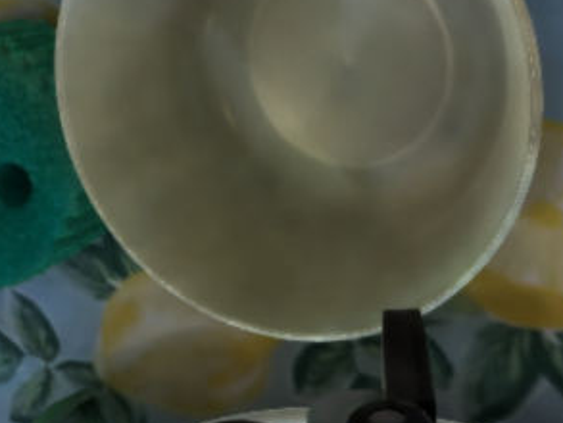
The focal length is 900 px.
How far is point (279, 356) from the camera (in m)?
0.35
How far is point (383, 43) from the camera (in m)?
0.30
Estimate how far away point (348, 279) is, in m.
0.28
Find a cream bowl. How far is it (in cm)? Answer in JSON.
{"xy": [319, 139], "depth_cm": 31.5}
